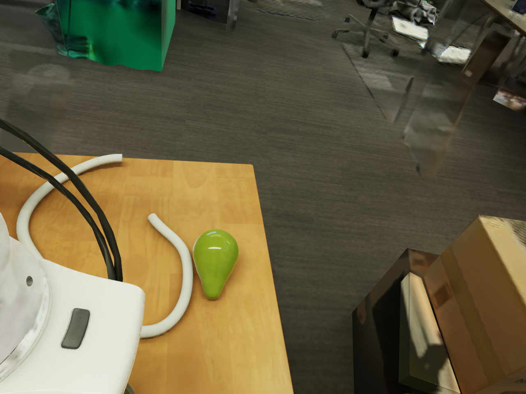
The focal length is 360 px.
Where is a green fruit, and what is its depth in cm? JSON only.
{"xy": [220, 261], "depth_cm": 47.4}
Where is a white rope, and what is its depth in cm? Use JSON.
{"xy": [174, 316], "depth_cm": 45.1}
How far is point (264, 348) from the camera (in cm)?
46.1
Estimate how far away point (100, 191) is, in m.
0.578
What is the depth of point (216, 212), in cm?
59.6
